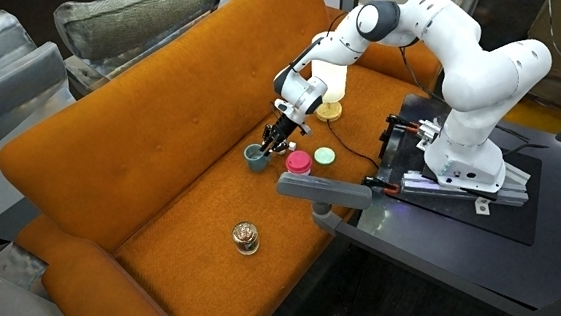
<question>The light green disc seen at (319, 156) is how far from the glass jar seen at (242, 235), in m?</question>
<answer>About 0.49 m.</answer>
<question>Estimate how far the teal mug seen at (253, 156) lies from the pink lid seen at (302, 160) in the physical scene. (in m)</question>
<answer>~0.30 m</answer>
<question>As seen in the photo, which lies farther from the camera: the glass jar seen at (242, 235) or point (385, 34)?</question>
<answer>My answer is the glass jar seen at (242, 235).</answer>
